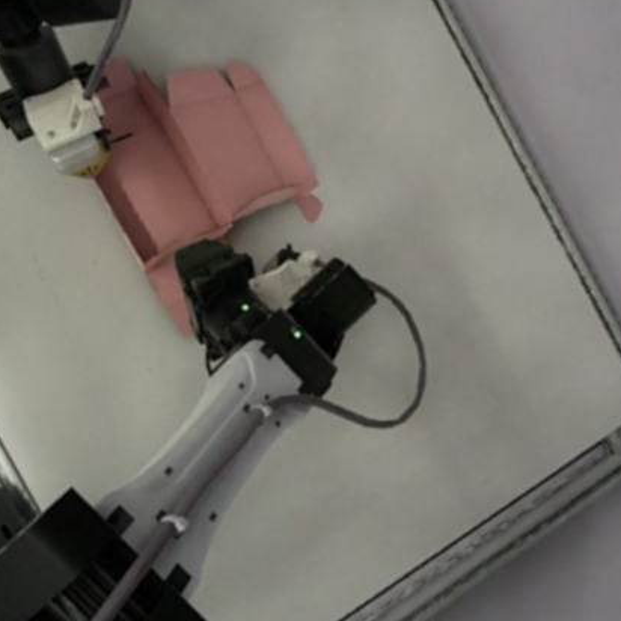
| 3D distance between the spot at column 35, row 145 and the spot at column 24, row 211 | 76 mm |
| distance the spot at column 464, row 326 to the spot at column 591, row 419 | 210 mm |
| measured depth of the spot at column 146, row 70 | 719 mm |
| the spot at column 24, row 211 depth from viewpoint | 675 mm |
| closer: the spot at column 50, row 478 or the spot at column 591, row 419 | the spot at column 50, row 478 |
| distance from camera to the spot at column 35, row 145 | 684 mm |
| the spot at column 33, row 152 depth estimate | 683 mm |
